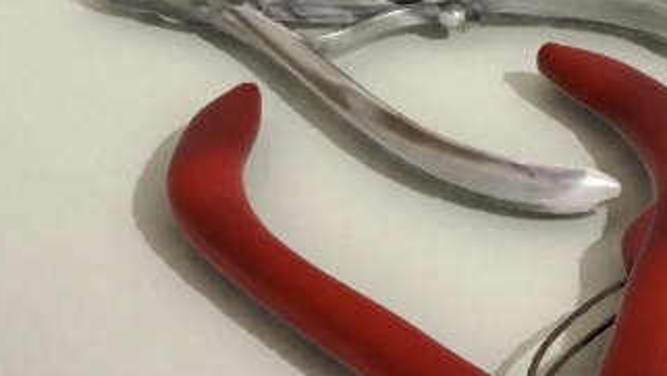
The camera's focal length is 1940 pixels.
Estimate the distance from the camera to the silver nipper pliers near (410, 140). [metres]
0.283 m
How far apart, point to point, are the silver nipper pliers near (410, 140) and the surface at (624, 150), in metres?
0.033 m
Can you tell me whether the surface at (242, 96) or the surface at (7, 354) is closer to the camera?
The surface at (7, 354)
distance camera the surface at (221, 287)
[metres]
0.264 m
